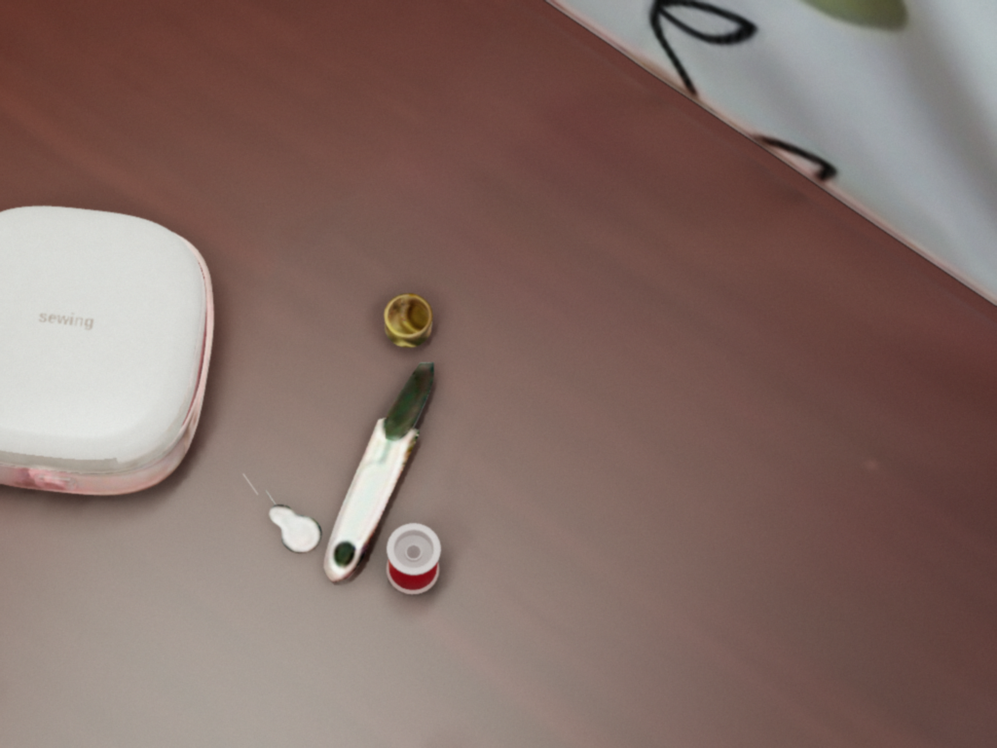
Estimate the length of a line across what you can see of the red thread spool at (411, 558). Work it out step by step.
Real span ≈ 2.1 cm
Edges: (388, 558), (439, 558)
Span in pixels = 439 − 388 = 51 px
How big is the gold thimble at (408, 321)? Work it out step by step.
Real span ≈ 2.4 cm
Edges: (408, 293), (408, 347)
Span in pixels = 347 − 293 = 54 px
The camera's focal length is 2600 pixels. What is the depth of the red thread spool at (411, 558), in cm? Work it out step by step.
Distance from the camera = focal length × real span / span in pixels = 2600 × 2.1 / 51 = 107.1 cm
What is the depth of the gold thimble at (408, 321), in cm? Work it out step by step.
Distance from the camera = focal length × real span / span in pixels = 2600 × 2.4 / 54 = 115.6 cm
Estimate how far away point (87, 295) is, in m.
1.105
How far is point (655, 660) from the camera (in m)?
1.105
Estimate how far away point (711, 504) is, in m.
1.134
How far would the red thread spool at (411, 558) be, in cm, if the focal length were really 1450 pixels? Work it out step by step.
Distance from the camera = focal length × real span / span in pixels = 1450 × 2.1 / 51 = 59.7 cm
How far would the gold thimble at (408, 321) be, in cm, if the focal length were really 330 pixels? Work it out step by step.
Distance from the camera = focal length × real span / span in pixels = 330 × 2.4 / 54 = 14.7 cm
